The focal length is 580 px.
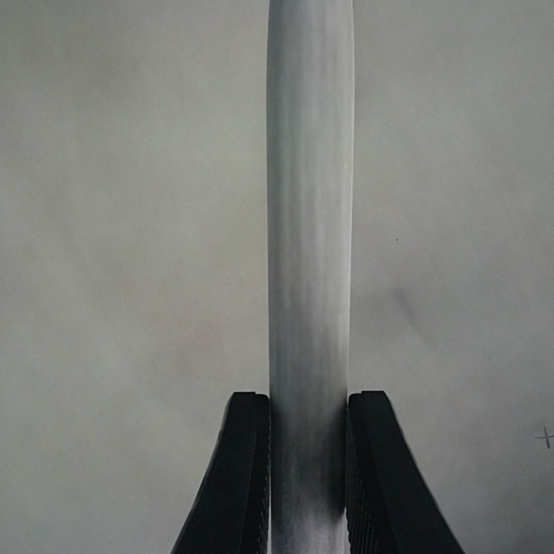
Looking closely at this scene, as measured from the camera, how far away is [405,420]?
9.23 inches

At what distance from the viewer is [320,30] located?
8.3cm

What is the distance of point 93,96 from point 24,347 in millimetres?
101

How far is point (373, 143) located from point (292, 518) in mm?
140

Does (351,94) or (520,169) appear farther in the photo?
(520,169)

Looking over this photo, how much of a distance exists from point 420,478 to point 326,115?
2.21 inches

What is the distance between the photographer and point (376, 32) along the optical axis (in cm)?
19.6

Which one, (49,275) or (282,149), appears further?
(49,275)

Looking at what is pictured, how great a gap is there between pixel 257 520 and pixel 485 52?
17.7 cm

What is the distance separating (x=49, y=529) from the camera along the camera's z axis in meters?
0.251

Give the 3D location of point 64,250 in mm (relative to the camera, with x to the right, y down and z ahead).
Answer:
(-80, -10, 218)

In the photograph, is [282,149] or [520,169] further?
[520,169]

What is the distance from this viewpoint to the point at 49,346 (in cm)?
22.8

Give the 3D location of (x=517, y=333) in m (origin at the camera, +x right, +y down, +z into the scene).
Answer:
(0.094, 0.022, 0.224)

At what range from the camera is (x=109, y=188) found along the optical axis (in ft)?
0.693

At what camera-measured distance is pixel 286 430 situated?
101 millimetres

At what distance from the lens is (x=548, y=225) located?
212 mm
